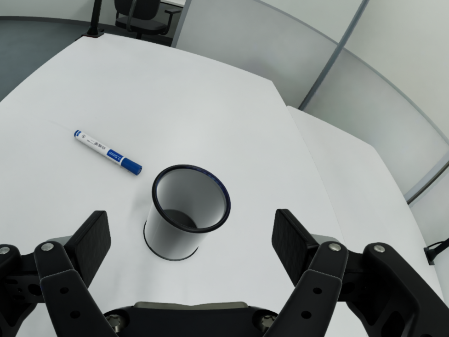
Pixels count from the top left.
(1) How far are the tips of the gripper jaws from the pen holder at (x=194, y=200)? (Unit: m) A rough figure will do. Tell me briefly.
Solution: Looks like 0.19 meters.
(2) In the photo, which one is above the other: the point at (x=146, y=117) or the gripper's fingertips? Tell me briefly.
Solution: In the photo, the point at (x=146, y=117) is above the gripper's fingertips.
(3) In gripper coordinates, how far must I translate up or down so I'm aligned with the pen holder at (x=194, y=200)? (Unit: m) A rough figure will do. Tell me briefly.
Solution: Shift 0.07 meters down.
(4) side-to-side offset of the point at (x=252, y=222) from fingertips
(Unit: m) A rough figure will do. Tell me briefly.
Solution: About 0.10 meters to the right.
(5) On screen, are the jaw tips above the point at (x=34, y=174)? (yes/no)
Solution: No.
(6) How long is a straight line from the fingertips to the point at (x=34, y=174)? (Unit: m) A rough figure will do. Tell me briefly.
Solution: Around 0.31 meters, I'd say.
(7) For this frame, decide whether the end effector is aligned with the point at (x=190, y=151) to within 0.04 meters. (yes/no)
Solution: yes
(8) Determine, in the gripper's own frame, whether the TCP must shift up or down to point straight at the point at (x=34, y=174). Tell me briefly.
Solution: Go down.
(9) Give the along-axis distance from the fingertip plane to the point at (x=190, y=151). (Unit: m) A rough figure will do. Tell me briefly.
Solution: The point at (x=190, y=151) is 0.33 meters ahead.
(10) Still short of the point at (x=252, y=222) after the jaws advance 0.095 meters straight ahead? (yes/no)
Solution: yes
